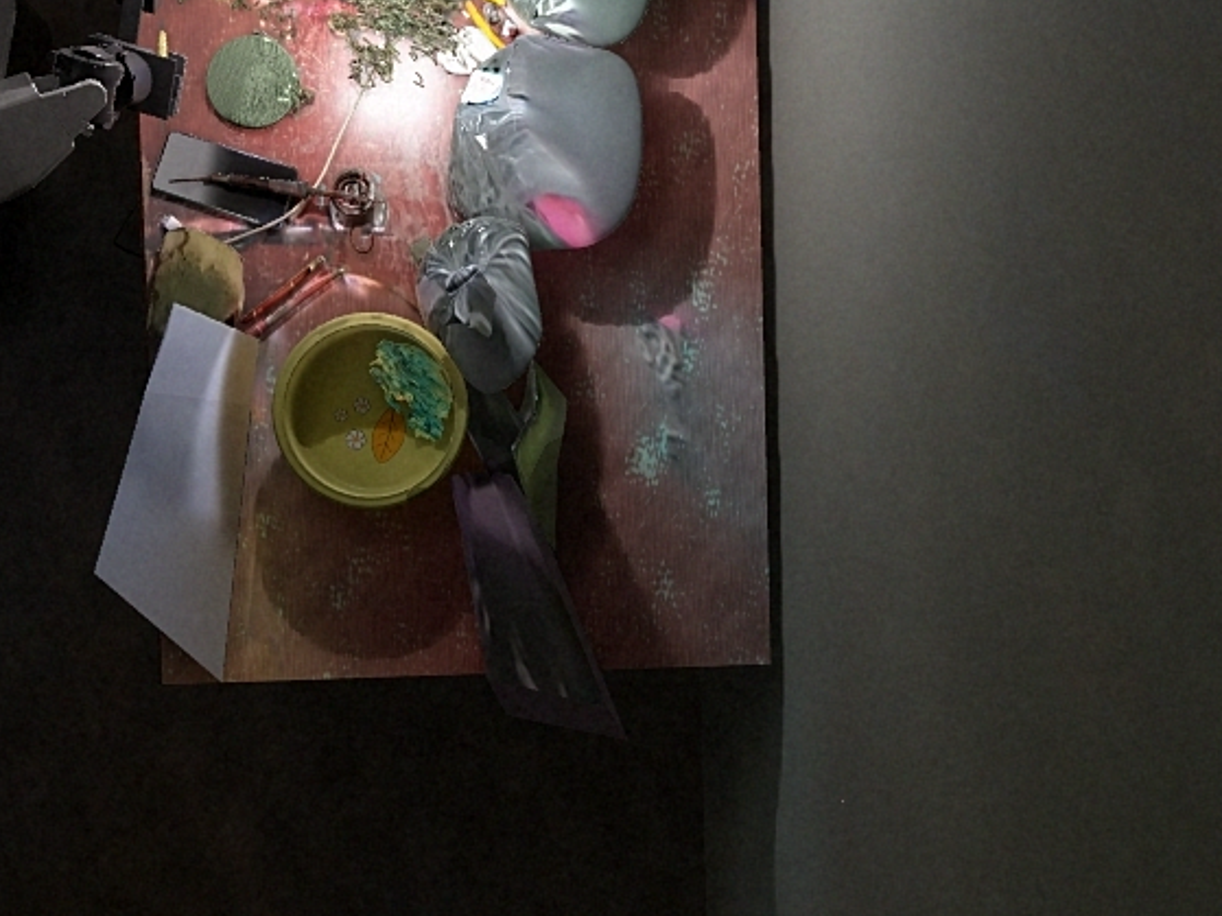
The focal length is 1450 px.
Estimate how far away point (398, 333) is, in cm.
176.9
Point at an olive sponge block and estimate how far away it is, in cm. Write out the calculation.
Location: (195, 265)
Edge pixels: (155, 280), (244, 297)
Apparent size = √((244 − 155)² + (297 − 280)²) = 91 px
Actual size ≈ 10.9 cm
Distance = focal length × actual size ÷ apparent size = 1450 × 10.9 ÷ 91 = 173.7 cm
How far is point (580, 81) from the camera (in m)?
1.707
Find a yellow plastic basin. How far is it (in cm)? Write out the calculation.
Location: (383, 455)
Edge pixels: (271, 410), (467, 410)
Apparent size = 467 − 271 = 196 px
Actual size ≈ 23.2 cm
Distance = focal length × actual size ÷ apparent size = 1450 × 23.2 ÷ 196 = 171.6 cm
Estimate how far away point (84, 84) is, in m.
1.443
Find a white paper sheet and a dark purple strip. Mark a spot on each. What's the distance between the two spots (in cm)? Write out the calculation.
White paper sheet: pixel (191, 405), depth ≈ 174.5 cm
Dark purple strip: pixel (541, 652), depth ≈ 176.3 cm
Gap in the image plane ≈ 51.5 cm
Depth gap = 176.3 − 174.5 = 1.8 cm
Distance = √(gap in the image plane² + depth gap²) = √(51.5² + 1.8²) = 51.5 cm
